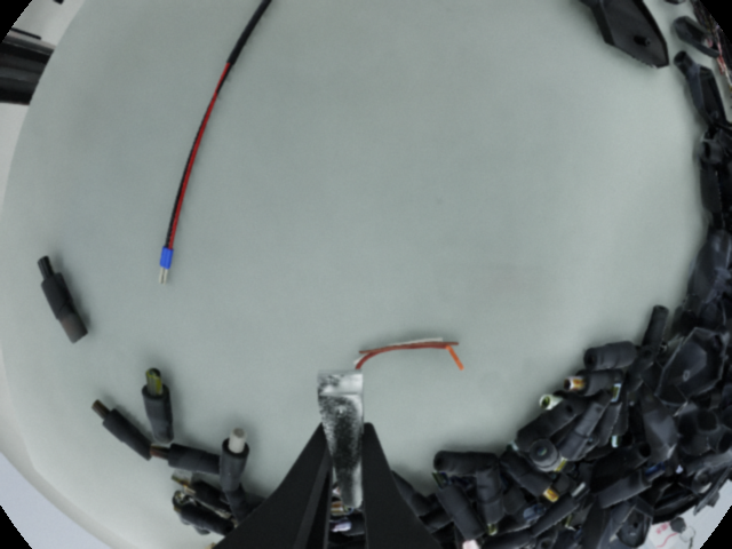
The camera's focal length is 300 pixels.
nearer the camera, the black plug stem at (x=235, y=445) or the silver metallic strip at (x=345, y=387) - The silver metallic strip.
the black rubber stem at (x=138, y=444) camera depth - 0.142 m.
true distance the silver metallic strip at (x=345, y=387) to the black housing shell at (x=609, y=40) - 0.220 m.
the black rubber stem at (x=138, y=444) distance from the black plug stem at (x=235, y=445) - 0.087 m.
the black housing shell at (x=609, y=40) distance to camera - 0.091 m.
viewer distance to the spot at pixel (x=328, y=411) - 0.071 m.
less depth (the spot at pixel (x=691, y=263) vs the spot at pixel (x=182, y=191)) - The spot at pixel (x=182, y=191).
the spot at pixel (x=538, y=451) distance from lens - 0.132 m.
